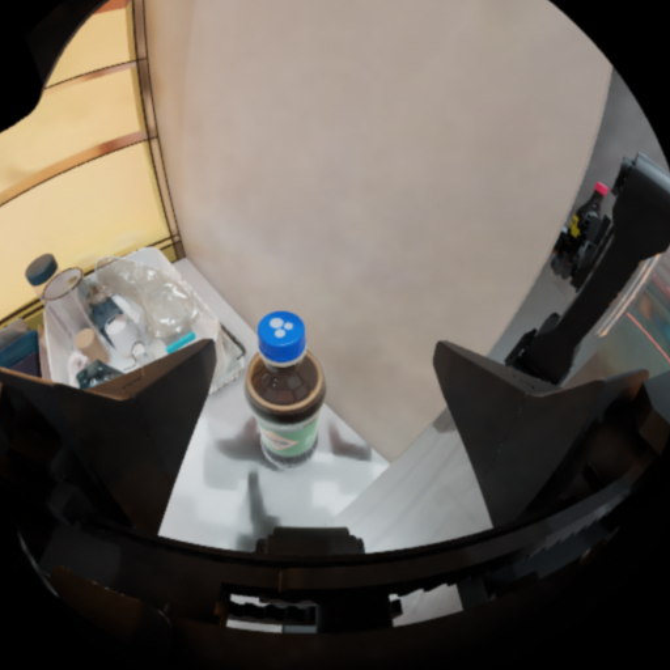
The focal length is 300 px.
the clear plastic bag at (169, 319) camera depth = 36.5 centimeters
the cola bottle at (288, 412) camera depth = 20.4 centimeters
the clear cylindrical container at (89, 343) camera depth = 33.6 centimeters
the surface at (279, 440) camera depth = 25.3 centimeters
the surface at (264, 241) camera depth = 29.9 centimeters
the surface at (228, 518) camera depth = 29.3 centimeters
